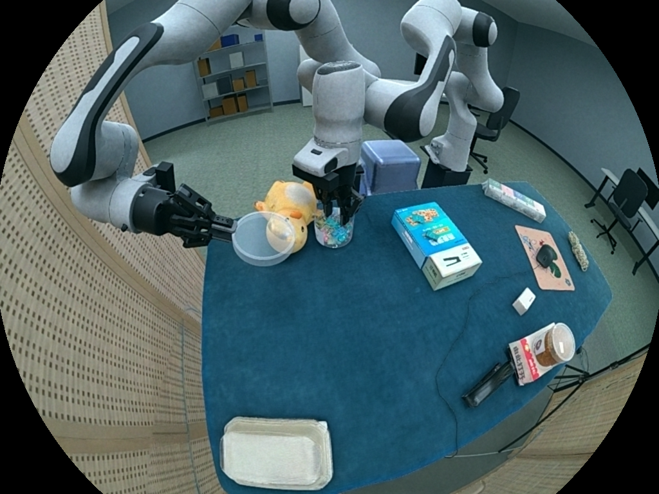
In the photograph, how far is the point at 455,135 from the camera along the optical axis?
71.7cm

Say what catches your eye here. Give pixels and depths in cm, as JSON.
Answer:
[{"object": "white stapler box", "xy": [462, 268], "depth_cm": 44.6}, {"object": "black stapler", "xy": [488, 388], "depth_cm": 29.1}, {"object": "blue cookie box", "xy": [452, 240], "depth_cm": 50.4}, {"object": "white lidded food container", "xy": [279, 444], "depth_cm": 24.2}]

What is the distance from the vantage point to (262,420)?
301mm

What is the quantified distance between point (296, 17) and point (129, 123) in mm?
800

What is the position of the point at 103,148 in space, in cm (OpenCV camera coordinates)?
(-31.7, -13.7, 19.0)

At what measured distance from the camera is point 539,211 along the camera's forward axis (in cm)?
60.6

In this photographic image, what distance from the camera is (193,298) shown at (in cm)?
104.3

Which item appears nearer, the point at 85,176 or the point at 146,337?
the point at 85,176

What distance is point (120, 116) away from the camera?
50.5 centimetres

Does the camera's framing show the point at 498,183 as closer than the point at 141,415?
No

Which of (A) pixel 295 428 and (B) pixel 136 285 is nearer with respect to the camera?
(A) pixel 295 428

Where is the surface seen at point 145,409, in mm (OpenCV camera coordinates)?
(-538, 474, 398)

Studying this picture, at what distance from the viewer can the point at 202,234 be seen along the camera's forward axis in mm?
328

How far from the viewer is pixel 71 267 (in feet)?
1.02

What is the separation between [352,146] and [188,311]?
3.473 feet

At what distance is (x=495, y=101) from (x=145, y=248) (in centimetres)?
137.9

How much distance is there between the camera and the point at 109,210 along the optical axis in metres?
0.24

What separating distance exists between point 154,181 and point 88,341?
44.4 cm
